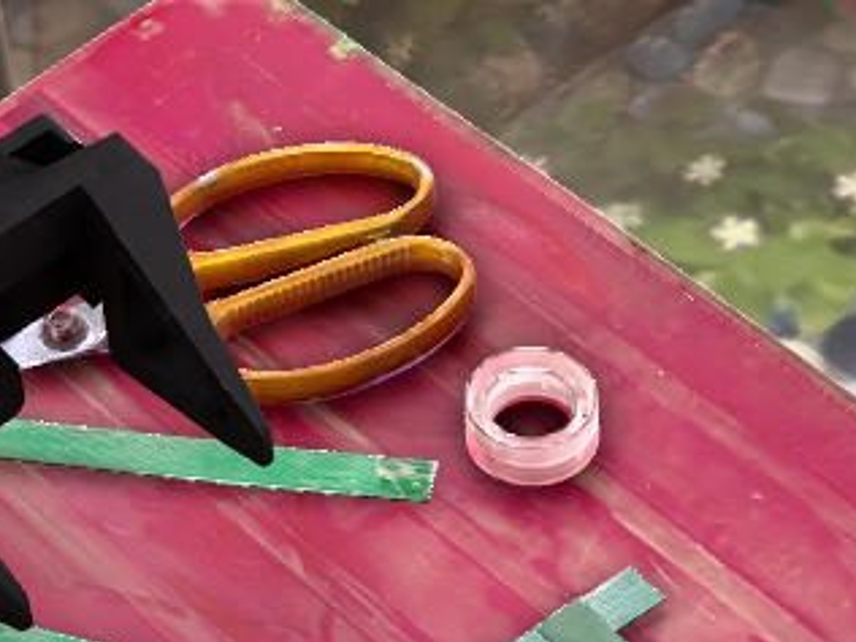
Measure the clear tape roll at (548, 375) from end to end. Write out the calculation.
Physical size ~ 4.1 cm
Endpoints: (465, 415), (598, 415)
Size in the image = 598 - 465 = 133 px
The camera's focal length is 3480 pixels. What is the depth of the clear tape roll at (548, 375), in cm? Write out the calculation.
Distance = focal length * physical size / size in the image = 3480 * 4.1 / 133 = 107.3 cm
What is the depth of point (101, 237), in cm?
87.1
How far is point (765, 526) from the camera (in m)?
0.998
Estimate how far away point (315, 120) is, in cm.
112.3
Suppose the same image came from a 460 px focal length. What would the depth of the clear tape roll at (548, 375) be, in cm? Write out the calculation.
Distance = focal length * physical size / size in the image = 460 * 4.1 / 133 = 14.2 cm
